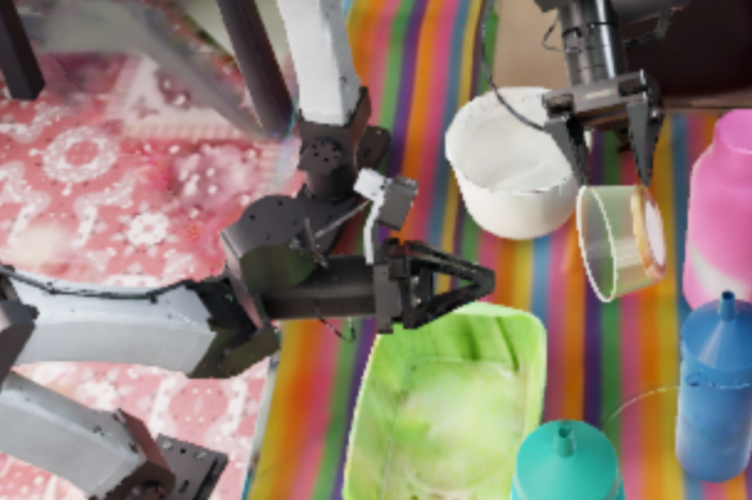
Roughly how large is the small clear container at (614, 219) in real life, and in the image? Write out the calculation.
Actual size: about 9.7 cm
Opposite edges: (611, 185), (632, 291)
Apparent size = sqrt((632 - 611)^2 + (291 - 185)^2) = 108 px
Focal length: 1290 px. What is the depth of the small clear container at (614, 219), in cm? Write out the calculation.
Depth = focal length * actual size / apparent size = 1290 * 9.7 / 108 = 115.9 cm
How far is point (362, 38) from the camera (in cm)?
173.7
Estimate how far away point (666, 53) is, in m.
1.619
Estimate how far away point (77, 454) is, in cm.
108.4
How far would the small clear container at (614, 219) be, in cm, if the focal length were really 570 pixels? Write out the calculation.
Depth = focal length * actual size / apparent size = 570 * 9.7 / 108 = 51.2 cm
